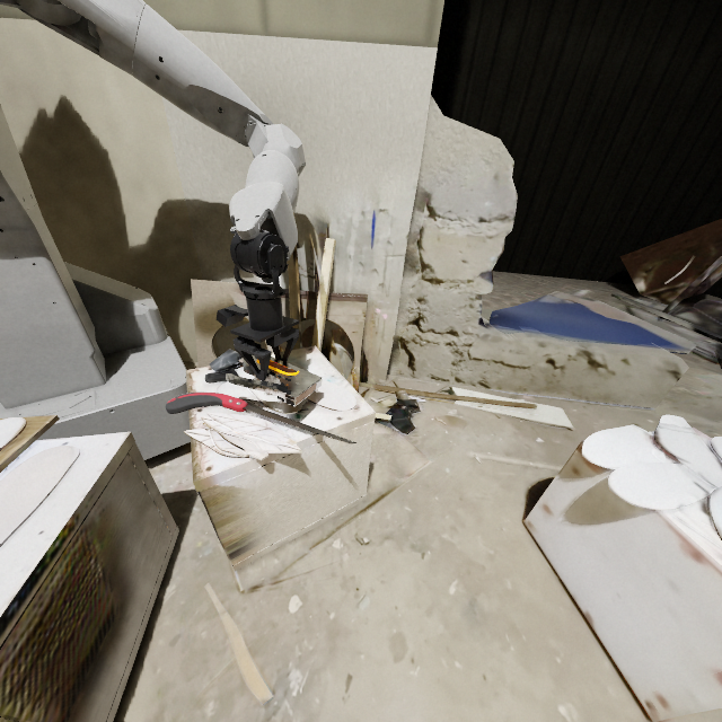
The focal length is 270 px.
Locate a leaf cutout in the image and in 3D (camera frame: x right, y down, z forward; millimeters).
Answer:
(260, 442), at (-165, 134, 440)

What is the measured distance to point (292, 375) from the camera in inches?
19.85

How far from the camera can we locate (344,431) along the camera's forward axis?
52.0 cm

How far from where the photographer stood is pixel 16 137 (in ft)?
2.66

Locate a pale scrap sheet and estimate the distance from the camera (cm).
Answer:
(526,414), 104.2 cm

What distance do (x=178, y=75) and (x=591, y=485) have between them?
43.94 inches

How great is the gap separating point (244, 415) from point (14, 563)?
0.929ft

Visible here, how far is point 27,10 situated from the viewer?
0.44m

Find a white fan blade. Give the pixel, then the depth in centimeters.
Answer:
[42,478], 36.0 centimeters

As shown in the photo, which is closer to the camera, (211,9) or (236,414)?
(236,414)

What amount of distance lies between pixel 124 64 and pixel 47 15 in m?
0.10

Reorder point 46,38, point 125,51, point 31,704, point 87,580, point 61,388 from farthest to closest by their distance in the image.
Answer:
point 46,38 → point 61,388 → point 125,51 → point 87,580 → point 31,704

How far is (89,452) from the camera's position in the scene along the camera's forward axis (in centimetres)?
40.4

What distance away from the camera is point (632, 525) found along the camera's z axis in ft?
1.46

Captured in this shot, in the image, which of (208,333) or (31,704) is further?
(208,333)

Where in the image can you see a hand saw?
[196, 398]

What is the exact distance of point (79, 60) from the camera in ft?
2.33

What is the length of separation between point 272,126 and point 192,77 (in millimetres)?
158

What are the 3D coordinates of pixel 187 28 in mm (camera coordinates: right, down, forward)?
(-430, -826, 668)

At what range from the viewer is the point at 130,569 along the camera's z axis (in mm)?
430

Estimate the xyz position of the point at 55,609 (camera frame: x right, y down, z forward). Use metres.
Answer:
(-0.343, 0.279, 0.301)
